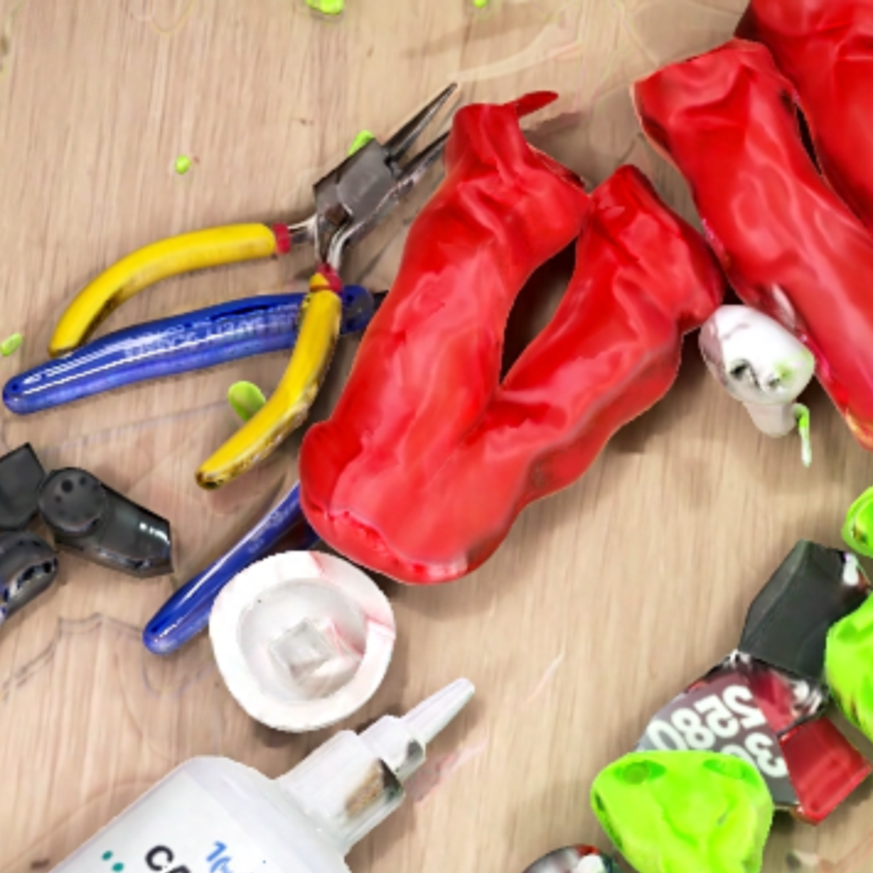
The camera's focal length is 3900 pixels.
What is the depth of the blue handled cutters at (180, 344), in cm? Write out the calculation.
True size ≈ 7.8 cm
Opposite edges: (2, 389), (304, 313)
Size in the image = √((304 − 2)² + (389 − 313)²) = 311 px
Depth = focal length × true size ÷ size in the image = 3900 × 7.8 ÷ 311 = 97.8 cm
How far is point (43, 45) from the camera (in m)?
1.008
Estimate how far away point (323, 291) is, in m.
0.982
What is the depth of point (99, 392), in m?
0.979
